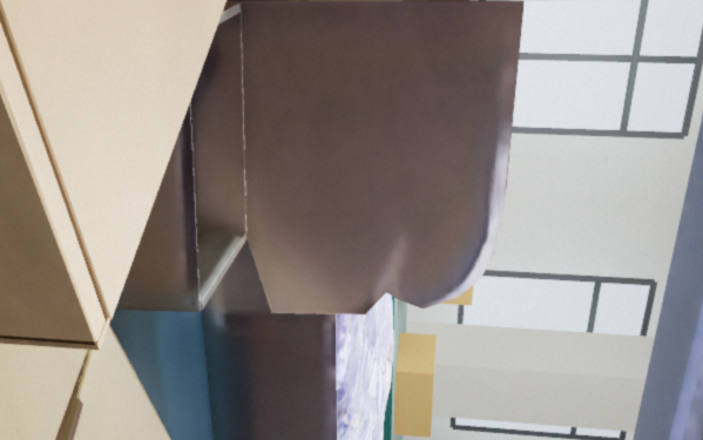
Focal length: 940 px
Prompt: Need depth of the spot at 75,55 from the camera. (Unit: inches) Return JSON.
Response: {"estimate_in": 7.1}

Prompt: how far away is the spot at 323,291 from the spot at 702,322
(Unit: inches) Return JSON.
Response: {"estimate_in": 35.4}

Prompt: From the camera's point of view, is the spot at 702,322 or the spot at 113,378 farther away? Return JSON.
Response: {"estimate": "spot at 702,322"}

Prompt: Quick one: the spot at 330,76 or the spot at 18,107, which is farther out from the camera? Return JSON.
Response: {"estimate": "spot at 330,76"}

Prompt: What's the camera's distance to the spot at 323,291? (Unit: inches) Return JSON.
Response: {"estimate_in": 24.4}

